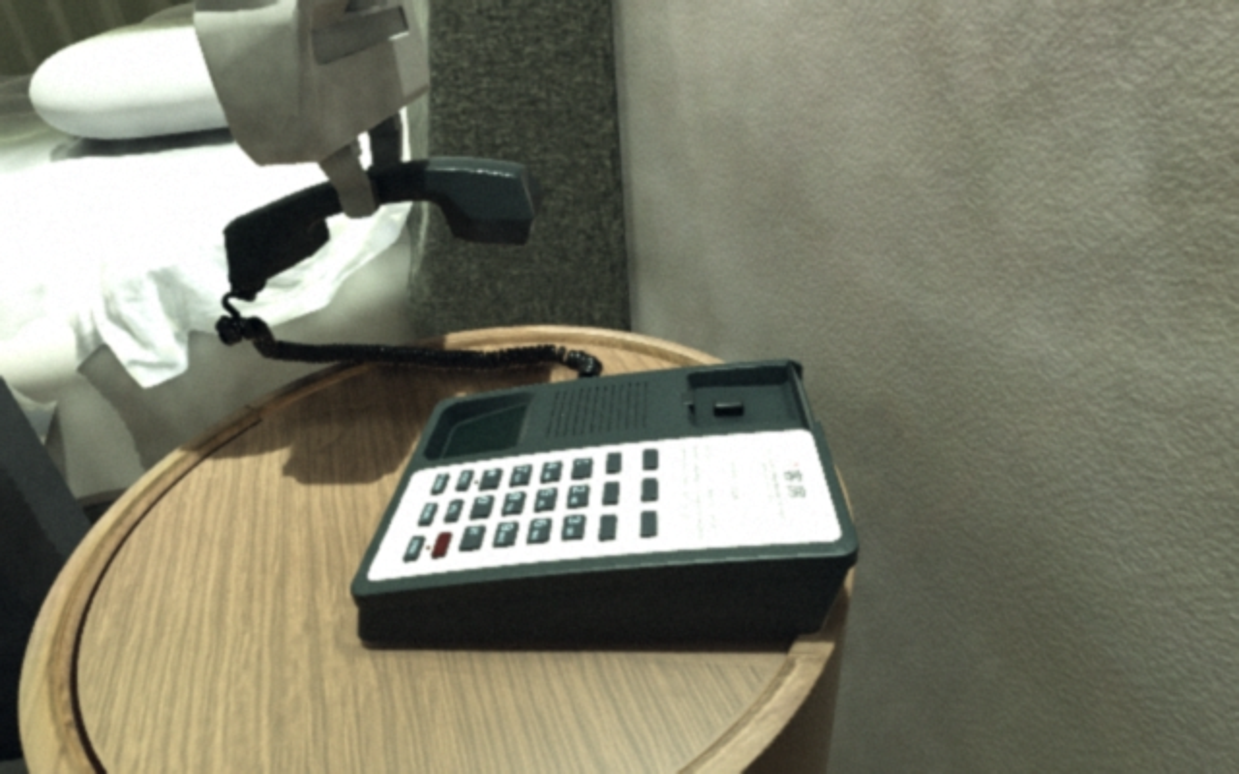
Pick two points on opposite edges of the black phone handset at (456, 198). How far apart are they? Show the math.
True span ≈ 9.7 cm
Opposite edges: (377, 190), (539, 207)
Apparent span = √((539 - 377)² + (207 - 190)²) = 163 px
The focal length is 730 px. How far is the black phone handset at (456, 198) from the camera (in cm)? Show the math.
Depth = focal length × true span / apparent span = 730 × 9.7 / 163 = 43.4 cm
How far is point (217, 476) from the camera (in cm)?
42.9
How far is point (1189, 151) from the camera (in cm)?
25.0
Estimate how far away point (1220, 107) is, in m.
0.24
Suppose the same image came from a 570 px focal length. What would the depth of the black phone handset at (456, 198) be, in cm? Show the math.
Depth = focal length × true span / apparent span = 570 × 9.7 / 163 = 33.9 cm
